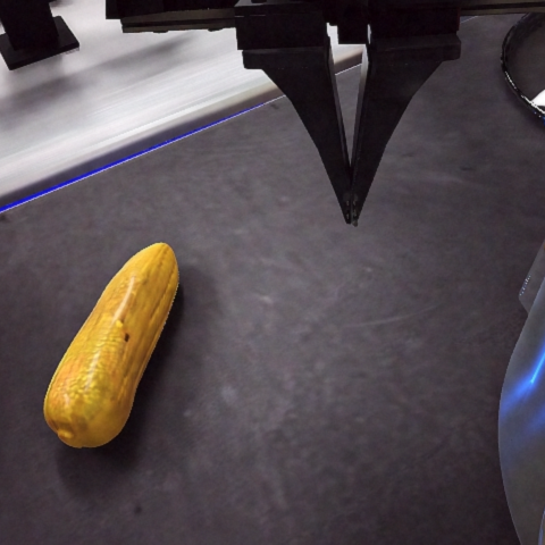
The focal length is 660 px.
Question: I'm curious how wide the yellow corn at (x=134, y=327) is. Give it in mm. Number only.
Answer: 39

